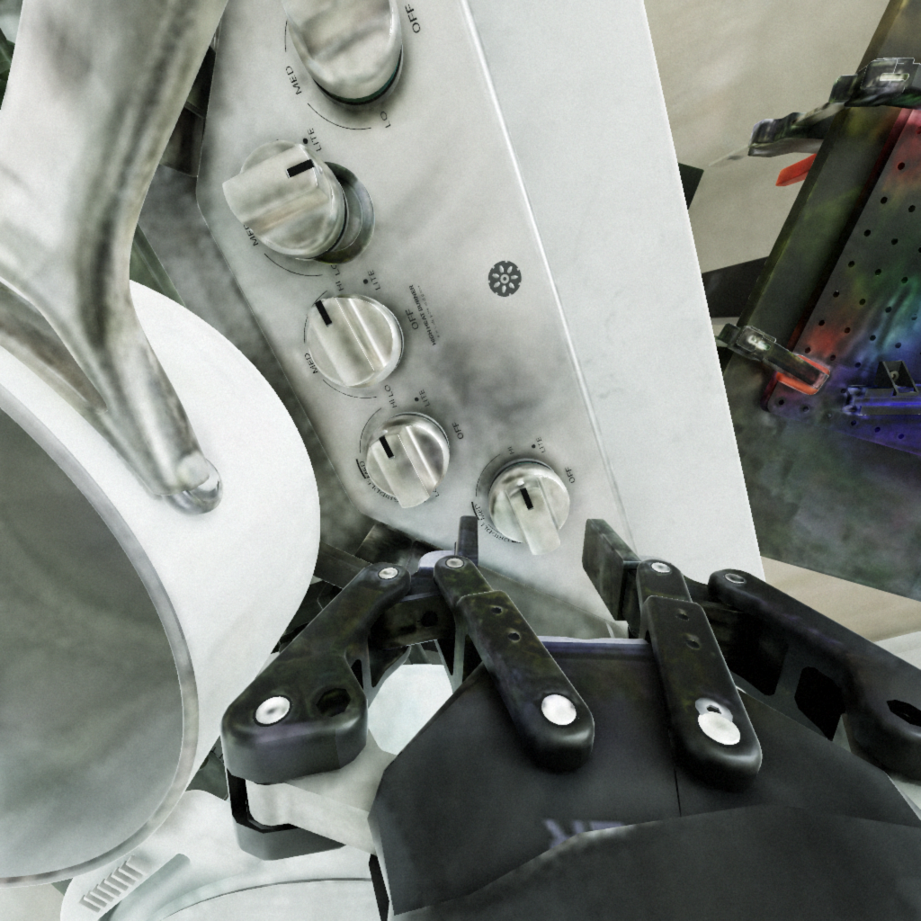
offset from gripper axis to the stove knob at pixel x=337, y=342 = 3 in to the left and 3 in up.
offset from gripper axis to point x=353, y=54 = 3 in to the left and 7 in up.
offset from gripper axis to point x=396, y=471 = 2 in to the left and 1 in up.
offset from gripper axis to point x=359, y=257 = 3 in to the left and 5 in up.
